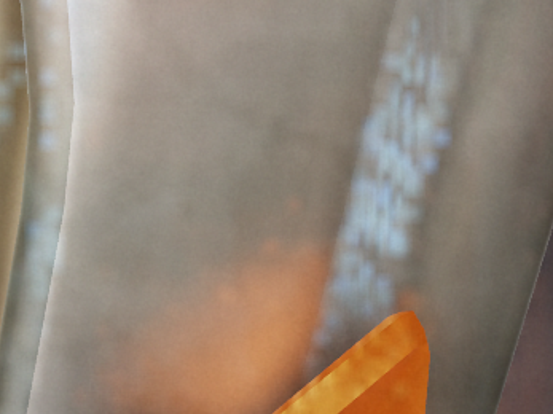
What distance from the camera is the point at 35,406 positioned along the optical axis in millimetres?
103

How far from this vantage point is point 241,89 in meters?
0.097

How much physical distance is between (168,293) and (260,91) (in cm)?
2.0

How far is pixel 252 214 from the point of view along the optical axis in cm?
10.0

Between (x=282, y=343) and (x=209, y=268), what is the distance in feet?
0.033

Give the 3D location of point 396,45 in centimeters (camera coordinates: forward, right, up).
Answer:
(9.6, 1.1, 1.4)

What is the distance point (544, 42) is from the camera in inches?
3.60

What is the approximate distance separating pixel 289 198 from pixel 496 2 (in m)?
0.025

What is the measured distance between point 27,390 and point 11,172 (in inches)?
6.13

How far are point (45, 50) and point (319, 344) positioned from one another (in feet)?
0.119

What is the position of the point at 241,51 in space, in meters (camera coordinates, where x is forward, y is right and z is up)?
(0.096, -0.003, 0.013)

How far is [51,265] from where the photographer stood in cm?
10.0

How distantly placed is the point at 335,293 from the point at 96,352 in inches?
0.90

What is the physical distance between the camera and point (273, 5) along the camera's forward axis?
9.5 centimetres

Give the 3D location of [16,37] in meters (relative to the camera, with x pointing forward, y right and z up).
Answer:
(0.248, -0.057, 0.037)

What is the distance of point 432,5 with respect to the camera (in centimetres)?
9.3

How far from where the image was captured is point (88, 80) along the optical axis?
96 millimetres

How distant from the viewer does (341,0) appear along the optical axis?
9.5 cm
